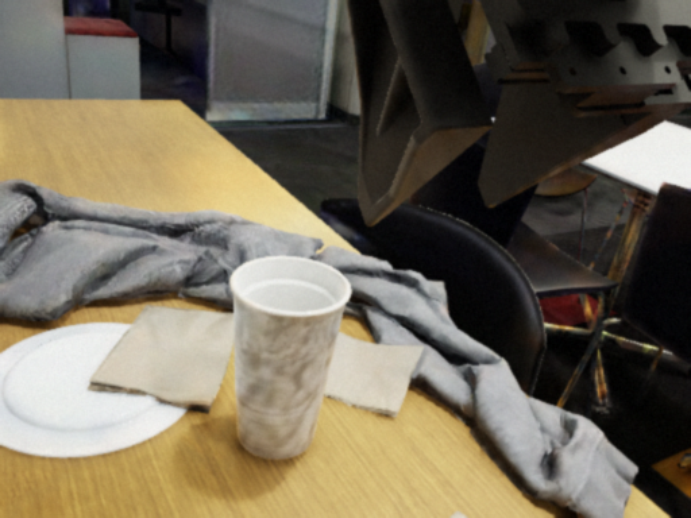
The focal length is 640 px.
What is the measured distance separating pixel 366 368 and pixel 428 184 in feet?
3.43

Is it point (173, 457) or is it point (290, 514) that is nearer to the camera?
point (290, 514)

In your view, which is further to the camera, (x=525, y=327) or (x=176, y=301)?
(x=525, y=327)

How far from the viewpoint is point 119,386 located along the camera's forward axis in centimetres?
53.9

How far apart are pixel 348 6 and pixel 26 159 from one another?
3.270 ft

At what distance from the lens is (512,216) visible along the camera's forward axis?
1.37 meters

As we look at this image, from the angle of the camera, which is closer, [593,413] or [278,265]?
[278,265]

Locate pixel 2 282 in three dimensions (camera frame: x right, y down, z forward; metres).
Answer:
(-0.359, 0.025, 0.664)

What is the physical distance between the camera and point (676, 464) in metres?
1.74

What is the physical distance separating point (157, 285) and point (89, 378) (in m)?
0.16

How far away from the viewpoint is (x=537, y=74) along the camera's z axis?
0.536ft

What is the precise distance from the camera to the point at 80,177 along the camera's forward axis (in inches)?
39.46

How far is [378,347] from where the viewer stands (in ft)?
2.17

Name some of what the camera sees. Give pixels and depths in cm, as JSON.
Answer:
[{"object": "brown napkin", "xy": [199, 359], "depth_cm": 61.0}, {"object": "cup", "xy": [271, 300], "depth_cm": 51.5}, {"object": "gray cloth", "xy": [181, 251], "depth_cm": 74.5}, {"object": "white plate", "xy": [64, 358], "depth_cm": 57.6}]

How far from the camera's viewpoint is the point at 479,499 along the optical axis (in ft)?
1.65

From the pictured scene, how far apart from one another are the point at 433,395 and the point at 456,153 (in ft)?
1.49

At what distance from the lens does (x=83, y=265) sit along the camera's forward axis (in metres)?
0.65

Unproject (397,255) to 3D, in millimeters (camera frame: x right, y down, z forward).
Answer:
(84, -5, 1023)
